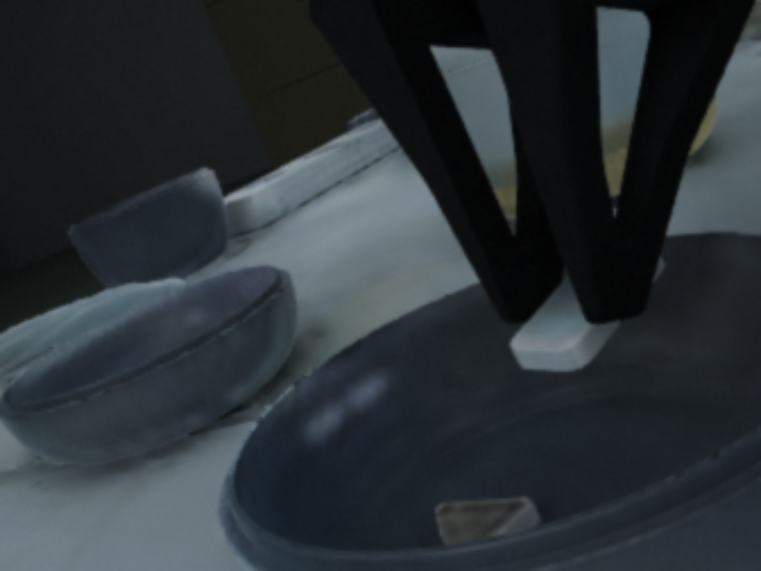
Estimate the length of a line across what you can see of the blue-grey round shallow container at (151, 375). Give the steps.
True size ≈ 12.6 cm
Edges: (19, 441), (296, 303)
Size in the image = sqrt((296 - 19)^2 + (441 - 303)^2) = 309 px
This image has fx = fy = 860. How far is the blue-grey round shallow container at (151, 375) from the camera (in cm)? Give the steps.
Depth = focal length * true size / size in the image = 860 * 12.6 / 309 = 35.1 cm
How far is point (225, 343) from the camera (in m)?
0.34
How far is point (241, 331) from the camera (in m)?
0.34
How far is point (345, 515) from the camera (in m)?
0.22
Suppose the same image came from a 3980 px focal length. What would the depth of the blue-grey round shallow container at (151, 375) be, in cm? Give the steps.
Depth = focal length * true size / size in the image = 3980 * 12.6 / 309 = 162.3 cm
